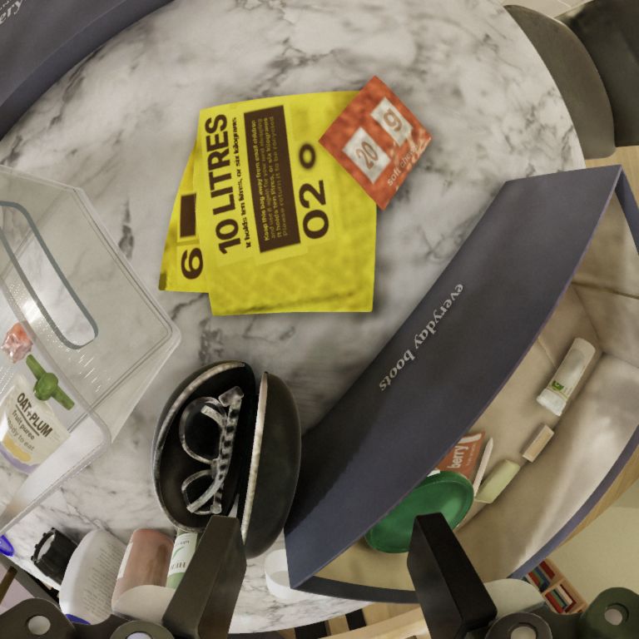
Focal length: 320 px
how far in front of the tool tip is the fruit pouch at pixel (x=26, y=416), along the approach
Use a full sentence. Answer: Along where the gripper points, the separation between its tips and the fruit pouch at pixel (x=26, y=416) is 0.096 m.
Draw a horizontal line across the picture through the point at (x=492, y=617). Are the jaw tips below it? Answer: No.
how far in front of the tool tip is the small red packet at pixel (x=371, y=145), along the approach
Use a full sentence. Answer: Along where the gripper points, the separation between its tips and the small red packet at pixel (x=371, y=145) is 0.126 m.
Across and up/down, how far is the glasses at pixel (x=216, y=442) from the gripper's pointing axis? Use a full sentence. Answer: The gripper should go 0.077 m to the left and 0.038 m down.
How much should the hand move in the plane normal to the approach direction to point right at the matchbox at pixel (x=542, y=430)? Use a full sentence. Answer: The gripper should go 0.248 m to the right and 0.079 m down.
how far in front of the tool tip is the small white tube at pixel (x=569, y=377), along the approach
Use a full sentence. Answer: Along where the gripper points, the separation between its tips and the small white tube at pixel (x=569, y=377) is 0.173 m.
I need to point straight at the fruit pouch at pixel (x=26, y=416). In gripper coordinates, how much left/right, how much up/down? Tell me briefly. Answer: Move 0.241 m to the left and 0.025 m down.
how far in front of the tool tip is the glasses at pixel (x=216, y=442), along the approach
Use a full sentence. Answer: Along where the gripper points, the separation between its tips and the glasses at pixel (x=216, y=442) is 0.136 m.
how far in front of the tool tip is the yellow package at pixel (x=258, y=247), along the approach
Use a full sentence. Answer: Along where the gripper points, the separation between its tips and the yellow package at pixel (x=258, y=247) is 0.132 m.
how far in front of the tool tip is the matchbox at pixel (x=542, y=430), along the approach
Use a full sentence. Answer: Along where the gripper points, the separation between its tips and the matchbox at pixel (x=542, y=430) is 0.202 m.
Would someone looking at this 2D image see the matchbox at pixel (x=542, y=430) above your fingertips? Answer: Yes.
